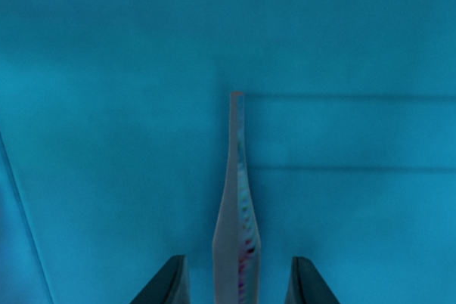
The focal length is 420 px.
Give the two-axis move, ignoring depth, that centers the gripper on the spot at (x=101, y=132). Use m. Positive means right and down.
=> [-0.026, -0.034]
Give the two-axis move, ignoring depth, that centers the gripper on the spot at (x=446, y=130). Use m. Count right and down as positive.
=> [0.044, -0.034]
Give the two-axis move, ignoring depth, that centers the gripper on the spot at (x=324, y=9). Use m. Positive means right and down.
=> [0.017, -0.058]
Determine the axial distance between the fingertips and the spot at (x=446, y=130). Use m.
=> 0.008
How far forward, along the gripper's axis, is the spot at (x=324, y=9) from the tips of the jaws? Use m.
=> 0.007
